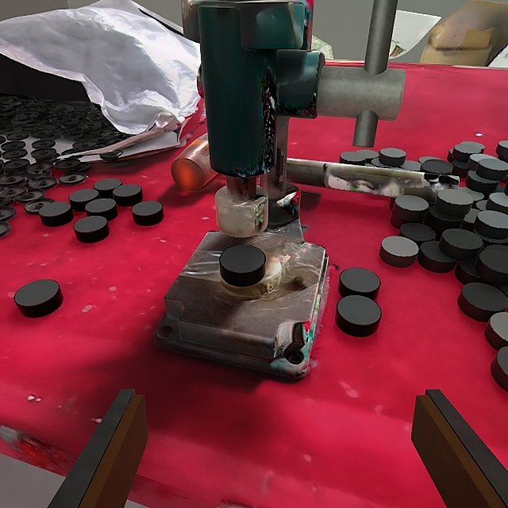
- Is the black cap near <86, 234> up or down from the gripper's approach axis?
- In the gripper frame, pointing straight at the black cap near <86, 234> requires the gripper to move down.
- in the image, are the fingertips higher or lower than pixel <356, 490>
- The fingertips are higher in the image.
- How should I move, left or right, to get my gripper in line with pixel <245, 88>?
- Pixel <245, 88>? left.
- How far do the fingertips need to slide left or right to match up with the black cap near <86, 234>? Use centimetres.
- Best guess: 17.7 cm to the left.
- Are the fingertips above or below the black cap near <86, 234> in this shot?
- In the shot, the fingertips are below the black cap near <86, 234>.
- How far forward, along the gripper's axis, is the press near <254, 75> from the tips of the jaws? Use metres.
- About 0.138 m along the axis.
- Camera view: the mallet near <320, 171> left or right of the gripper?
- Right!
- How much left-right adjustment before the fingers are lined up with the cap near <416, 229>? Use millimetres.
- Should be 158 mm to the right.
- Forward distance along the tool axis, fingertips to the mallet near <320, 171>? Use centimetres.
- Looks like 37.3 cm.
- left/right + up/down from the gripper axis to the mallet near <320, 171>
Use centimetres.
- You'd move 7.0 cm to the right and 4.1 cm up.
